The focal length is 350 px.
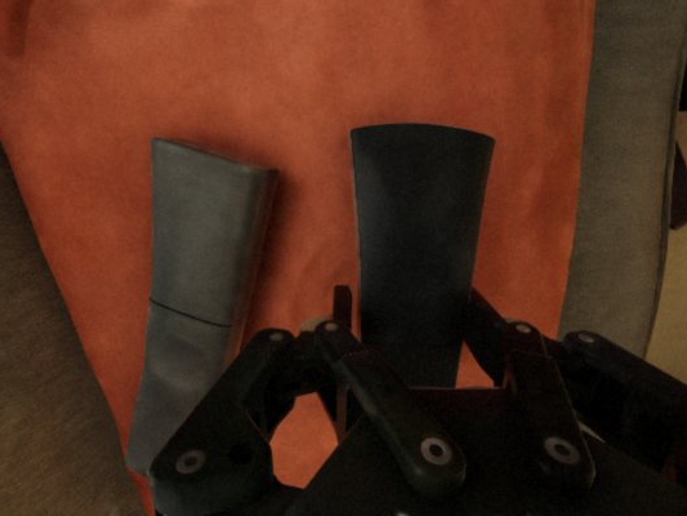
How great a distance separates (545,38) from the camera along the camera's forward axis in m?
0.166

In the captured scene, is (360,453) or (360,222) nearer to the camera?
(360,453)

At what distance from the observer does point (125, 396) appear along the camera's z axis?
21.7cm

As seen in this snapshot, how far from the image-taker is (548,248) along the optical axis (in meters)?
0.219

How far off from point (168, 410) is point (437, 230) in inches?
6.52

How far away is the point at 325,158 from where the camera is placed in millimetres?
158

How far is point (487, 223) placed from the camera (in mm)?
189

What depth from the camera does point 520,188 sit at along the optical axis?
18.8cm

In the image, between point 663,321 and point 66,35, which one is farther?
point 663,321

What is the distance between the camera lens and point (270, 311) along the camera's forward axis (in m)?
0.187

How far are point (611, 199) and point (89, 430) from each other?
0.499m

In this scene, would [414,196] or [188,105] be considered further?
[188,105]

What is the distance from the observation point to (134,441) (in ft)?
0.637

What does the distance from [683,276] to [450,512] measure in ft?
3.599

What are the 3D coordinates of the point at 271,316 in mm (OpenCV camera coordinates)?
(-39, 32, 187)

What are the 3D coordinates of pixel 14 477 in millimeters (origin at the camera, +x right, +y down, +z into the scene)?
(-220, 147, 232)
